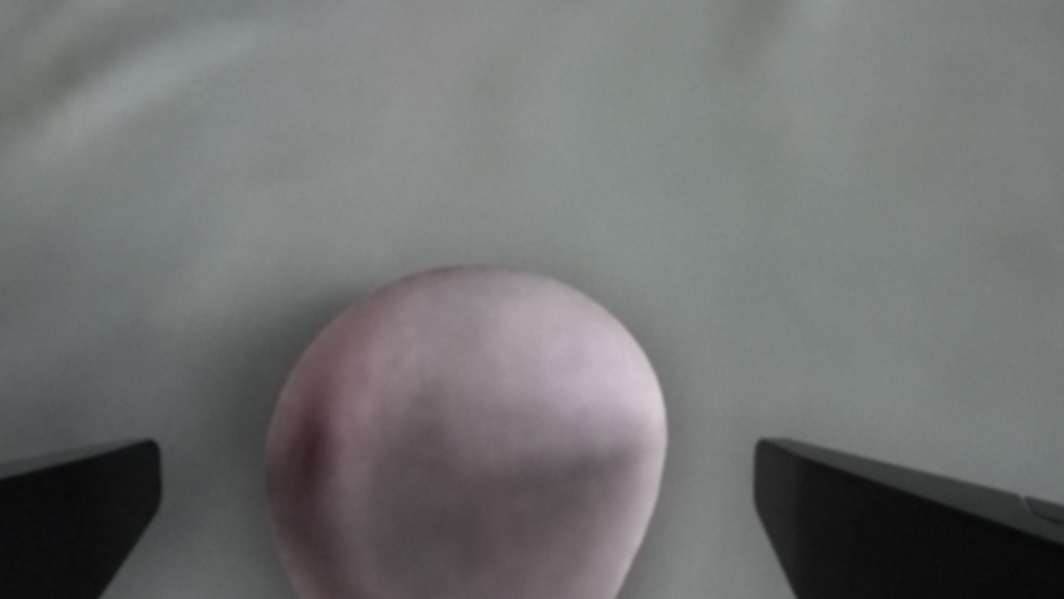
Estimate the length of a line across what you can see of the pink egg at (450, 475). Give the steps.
Real size ≈ 5.8 cm
Endpoints: (281, 396), (631, 561)
Size in pixels = √((631 - 281)² + (561 - 396)²) = 387 px
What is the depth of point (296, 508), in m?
0.083
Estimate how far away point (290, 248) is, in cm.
16.0
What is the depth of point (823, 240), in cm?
15.9
